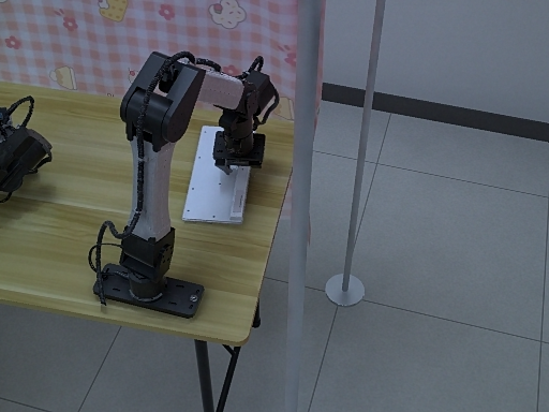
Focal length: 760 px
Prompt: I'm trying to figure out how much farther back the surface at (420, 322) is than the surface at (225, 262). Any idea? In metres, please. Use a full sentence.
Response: How much farther the surface at (420, 322) is than the surface at (225, 262) from the camera: 0.79 m.

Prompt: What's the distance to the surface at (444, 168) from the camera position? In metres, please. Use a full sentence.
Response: Relative to the camera, the surface at (444, 168) sits at a depth of 2.71 m.

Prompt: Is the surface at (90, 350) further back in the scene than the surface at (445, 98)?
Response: No

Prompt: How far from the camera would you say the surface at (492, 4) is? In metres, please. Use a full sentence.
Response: The estimated depth of the surface at (492, 4) from the camera is 2.49 m.

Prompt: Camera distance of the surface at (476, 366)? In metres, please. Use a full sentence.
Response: The camera's distance to the surface at (476, 366) comes out to 2.17 m.

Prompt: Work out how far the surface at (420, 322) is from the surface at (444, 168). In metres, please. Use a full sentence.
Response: The real-world distance between the surface at (420, 322) and the surface at (444, 168) is approximately 0.67 m.

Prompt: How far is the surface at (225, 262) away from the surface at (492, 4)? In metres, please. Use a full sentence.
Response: The distance of the surface at (225, 262) from the surface at (492, 4) is about 1.50 m.

